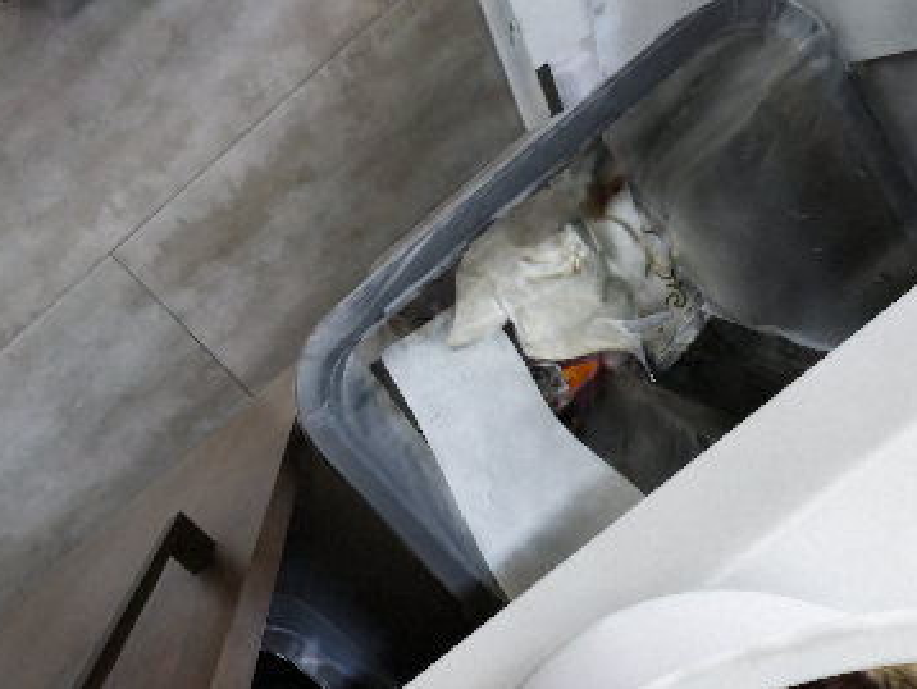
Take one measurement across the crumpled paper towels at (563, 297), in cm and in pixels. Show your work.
Actual size ≈ 12.8 cm
Edge pixels: (554, 360), (578, 207)
Apparent size = sqrt((578 - 554)^2 + (360 - 207)^2) = 155 px
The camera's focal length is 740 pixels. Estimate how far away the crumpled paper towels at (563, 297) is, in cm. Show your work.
Distance from the camera = focal length * actual size / apparent size = 740 * 12.8 / 155 = 61.1 cm
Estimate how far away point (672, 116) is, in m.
0.534
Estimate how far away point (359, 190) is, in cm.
95.0
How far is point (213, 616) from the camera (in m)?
0.369
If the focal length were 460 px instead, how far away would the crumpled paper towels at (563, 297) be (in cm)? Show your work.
Distance from the camera = focal length * actual size / apparent size = 460 * 12.8 / 155 = 38.0 cm
